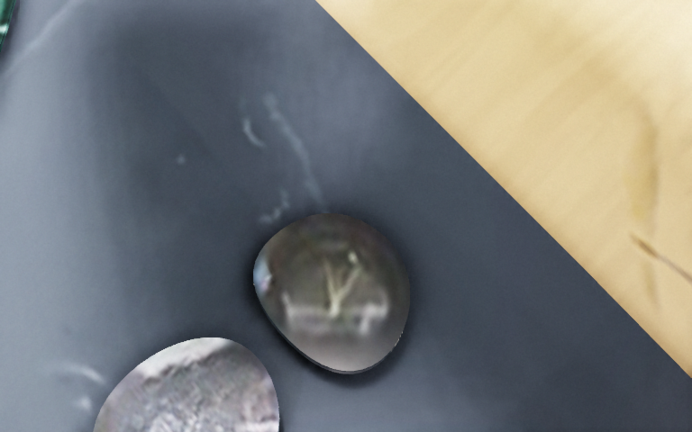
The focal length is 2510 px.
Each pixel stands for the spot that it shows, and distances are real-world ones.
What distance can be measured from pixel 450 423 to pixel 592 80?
0.271 feet

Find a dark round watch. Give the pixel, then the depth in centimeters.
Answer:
(358, 306), 53.5 centimeters

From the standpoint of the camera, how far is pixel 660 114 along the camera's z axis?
553mm

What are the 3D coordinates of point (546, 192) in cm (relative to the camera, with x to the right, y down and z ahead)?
(4.4, -0.5, 55.0)

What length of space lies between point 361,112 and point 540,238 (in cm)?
4.8

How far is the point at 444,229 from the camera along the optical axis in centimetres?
54.6

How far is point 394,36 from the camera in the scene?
555 millimetres

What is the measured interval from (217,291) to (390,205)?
0.138 feet

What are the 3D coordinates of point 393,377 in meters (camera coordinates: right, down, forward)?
(0.010, 0.035, 0.541)

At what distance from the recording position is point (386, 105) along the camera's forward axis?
1.804 feet

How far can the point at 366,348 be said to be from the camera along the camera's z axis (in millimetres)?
533

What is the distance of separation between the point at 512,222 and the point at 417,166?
2.4 centimetres

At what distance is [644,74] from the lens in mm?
555

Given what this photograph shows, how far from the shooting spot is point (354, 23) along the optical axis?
555 millimetres

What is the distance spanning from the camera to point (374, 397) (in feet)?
1.772
